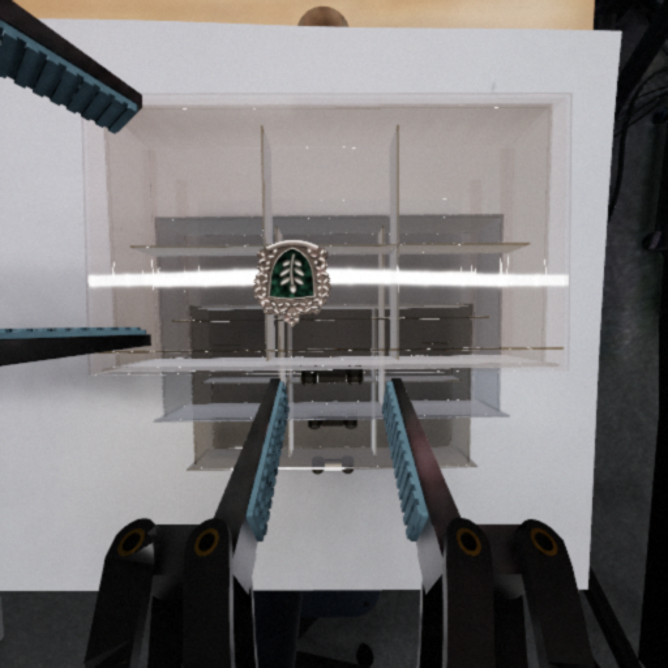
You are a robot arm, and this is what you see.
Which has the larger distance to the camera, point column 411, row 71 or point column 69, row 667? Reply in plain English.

Between point column 411, row 71 and point column 69, row 667, the more distant from the lens is point column 69, row 667.

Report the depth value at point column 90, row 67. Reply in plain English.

From the look of it, point column 90, row 67 is 3 in from the camera.

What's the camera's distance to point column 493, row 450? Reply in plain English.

The range from the camera to point column 493, row 450 is 9 in.

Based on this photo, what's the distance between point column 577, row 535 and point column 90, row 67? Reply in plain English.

Measured point to point, point column 577, row 535 and point column 90, row 67 are 17 in apart.

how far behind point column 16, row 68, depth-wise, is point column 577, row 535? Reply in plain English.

The distance from the camera to point column 577, row 535 exceeds that to point column 16, row 68 by 6 in.

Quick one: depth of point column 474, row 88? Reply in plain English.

The camera depth at point column 474, row 88 is 8 in.

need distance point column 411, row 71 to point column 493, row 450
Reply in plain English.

The 3D distance between point column 411, row 71 and point column 493, row 450 comes to 13 in.

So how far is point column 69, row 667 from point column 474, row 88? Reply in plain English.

The distance from point column 69, row 667 to point column 474, row 88 is 74 in.

